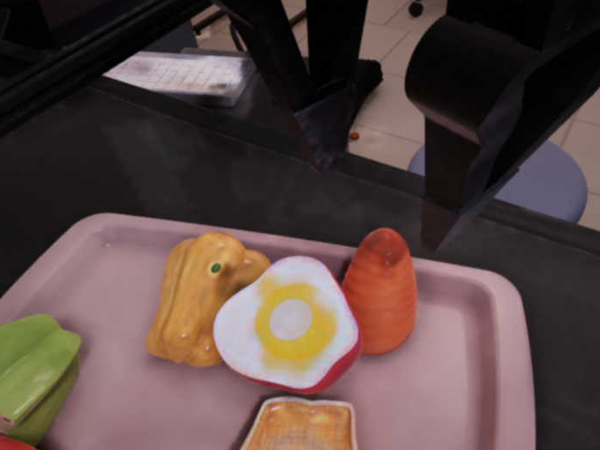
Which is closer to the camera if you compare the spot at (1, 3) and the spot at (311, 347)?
spot at (311, 347)

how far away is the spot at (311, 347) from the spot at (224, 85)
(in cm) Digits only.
70.4

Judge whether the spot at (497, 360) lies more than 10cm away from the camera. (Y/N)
Y

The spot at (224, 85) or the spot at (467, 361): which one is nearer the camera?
spot at (467, 361)

